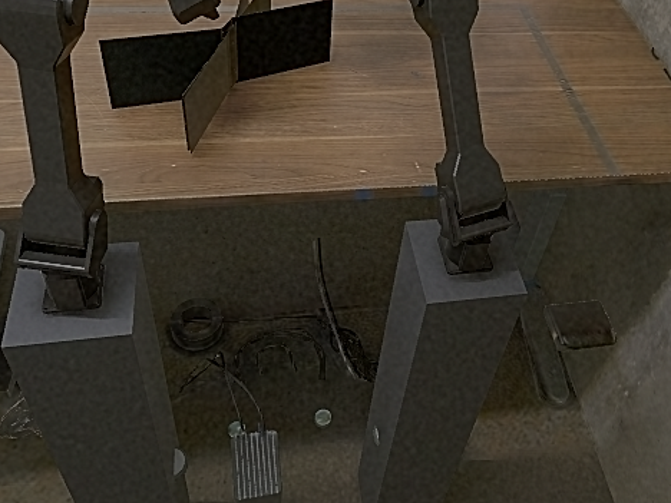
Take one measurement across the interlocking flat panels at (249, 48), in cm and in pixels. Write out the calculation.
Actual size ≈ 37.2 cm
Opposite edges: (119, 108), (332, 11)
Size in the image = √((332 − 119)² + (108 − 11)²) = 234 px
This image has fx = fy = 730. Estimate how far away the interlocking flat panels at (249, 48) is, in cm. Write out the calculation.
Distance from the camera = focal length × actual size / size in the image = 730 × 37.2 / 234 = 116.1 cm
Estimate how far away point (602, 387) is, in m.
1.696
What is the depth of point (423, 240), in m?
1.023
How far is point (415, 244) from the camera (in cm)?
101.5
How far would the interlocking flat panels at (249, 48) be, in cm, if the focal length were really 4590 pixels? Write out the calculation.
Distance from the camera = focal length × actual size / size in the image = 4590 × 37.2 / 234 = 729.7 cm
